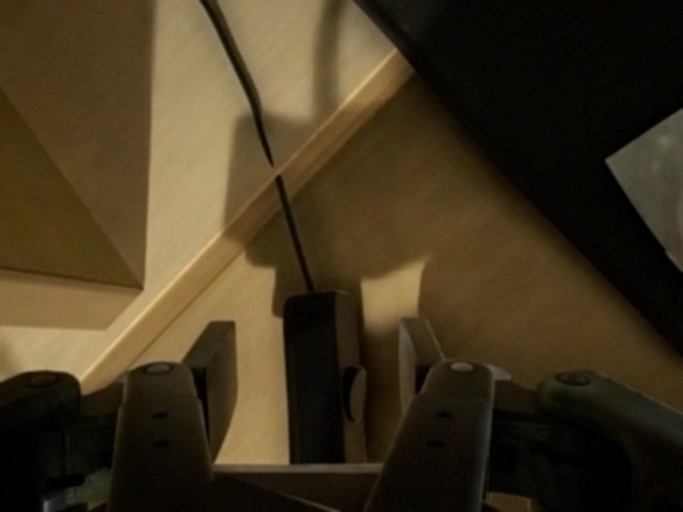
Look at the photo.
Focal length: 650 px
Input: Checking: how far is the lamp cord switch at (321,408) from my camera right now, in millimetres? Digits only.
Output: 168
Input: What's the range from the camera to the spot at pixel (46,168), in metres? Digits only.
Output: 0.207
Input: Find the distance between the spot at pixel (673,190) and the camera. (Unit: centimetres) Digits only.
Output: 15.2
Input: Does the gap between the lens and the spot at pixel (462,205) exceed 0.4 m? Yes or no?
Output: No.
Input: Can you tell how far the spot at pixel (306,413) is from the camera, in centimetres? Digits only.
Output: 16.9
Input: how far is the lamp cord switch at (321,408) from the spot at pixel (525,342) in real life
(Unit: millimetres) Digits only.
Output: 56
